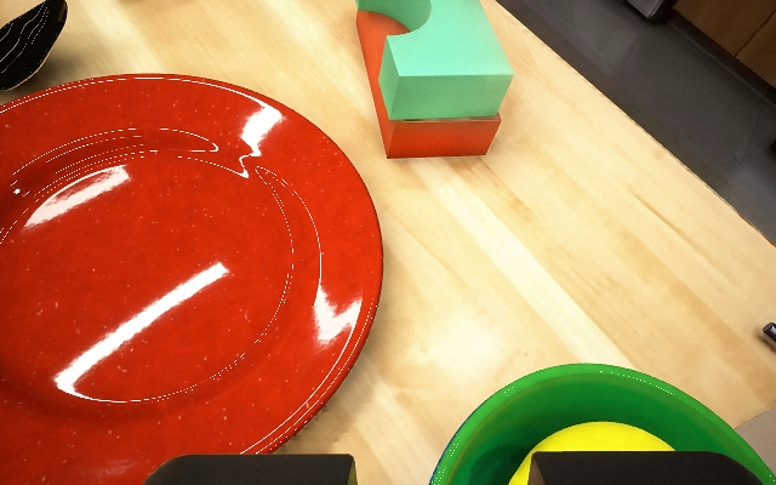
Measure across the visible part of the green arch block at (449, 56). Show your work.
Actual size ~ 7.8 cm
Endpoints: (381, 59), (505, 55)
Size in the image = sqrt((505 - 381)**2 + (59 - 55)**2) = 124 px
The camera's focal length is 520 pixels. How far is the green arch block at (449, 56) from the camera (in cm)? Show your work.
Depth = focal length * actual size / size in the image = 520 * 7.8 / 124 = 32.7 cm
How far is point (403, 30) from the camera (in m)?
0.383
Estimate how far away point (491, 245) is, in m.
0.338
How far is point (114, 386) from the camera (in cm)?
25.2
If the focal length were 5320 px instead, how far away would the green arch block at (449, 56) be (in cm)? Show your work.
Depth = focal length * actual size / size in the image = 5320 * 7.8 / 124 = 334.6 cm
